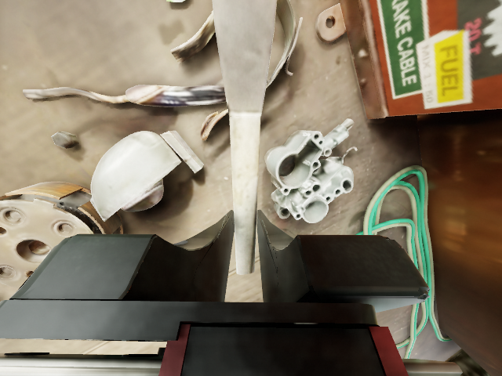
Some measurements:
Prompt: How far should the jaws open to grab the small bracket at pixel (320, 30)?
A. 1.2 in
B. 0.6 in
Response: A.

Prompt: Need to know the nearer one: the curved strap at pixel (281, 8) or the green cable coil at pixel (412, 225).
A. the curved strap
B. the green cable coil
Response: A.

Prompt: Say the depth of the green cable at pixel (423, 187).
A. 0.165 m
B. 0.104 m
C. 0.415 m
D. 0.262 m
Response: D.

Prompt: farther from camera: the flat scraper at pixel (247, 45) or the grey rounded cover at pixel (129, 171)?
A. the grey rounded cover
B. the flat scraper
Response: A.

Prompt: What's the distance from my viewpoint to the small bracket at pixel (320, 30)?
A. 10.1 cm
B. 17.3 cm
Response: B.

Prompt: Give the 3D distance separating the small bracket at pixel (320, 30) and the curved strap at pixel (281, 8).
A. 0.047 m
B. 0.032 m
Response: A.

